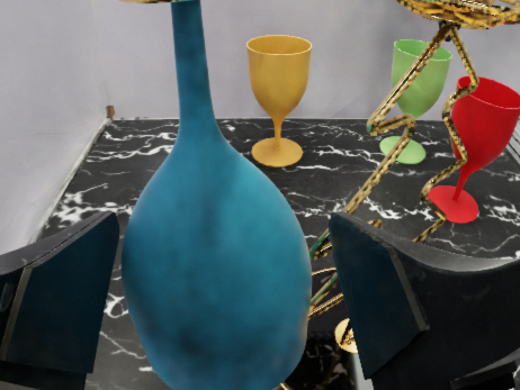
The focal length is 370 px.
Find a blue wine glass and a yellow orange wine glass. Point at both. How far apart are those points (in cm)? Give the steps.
Blue wine glass: at (234, 345), depth ≈ 11.4 cm
Yellow orange wine glass: at (266, 55), depth ≈ 42.9 cm
Difference across the image ≈ 18.6 cm
Depth difference = 42.9 − 11.4 = 31.5 cm
Straight-line distance = √(difference across the image² + depth difference²) = √(18.6² + 31.5²) = 36.6 cm
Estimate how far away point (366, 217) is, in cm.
43.3
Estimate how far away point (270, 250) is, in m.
0.11
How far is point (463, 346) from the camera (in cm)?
6.2
